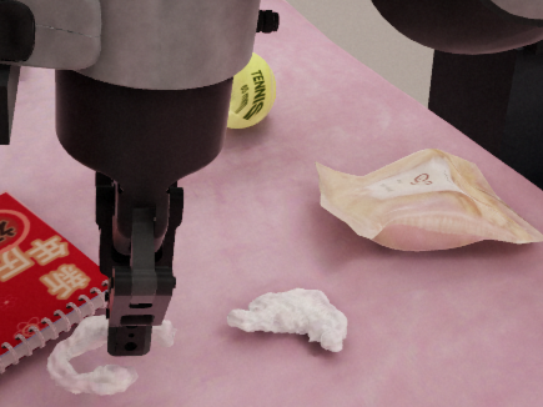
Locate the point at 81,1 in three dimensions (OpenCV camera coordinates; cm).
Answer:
(-6.7, -7.1, 28.7)

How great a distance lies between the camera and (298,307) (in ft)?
1.651

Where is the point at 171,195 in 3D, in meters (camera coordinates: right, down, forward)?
(-0.045, -0.004, 0.373)

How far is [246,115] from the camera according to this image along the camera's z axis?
67.4 centimetres

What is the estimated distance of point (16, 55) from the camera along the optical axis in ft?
0.985

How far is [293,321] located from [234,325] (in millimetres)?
37

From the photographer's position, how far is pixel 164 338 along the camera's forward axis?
1.435ft

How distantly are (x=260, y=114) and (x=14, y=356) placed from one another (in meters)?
0.294

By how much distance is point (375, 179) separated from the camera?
23.23 inches

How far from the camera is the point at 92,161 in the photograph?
0.337m

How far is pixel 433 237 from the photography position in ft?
1.803

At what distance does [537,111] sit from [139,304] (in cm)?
63.8

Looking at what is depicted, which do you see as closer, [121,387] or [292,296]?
[121,387]

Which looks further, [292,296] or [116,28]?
[292,296]

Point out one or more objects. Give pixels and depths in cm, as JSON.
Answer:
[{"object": "tan snack bag", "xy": [385, 210], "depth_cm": 53.5}, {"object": "crumpled white scrap", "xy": [109, 385], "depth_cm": 41.5}]

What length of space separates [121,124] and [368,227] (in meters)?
0.245

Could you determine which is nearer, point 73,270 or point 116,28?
point 116,28

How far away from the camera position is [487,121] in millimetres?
893
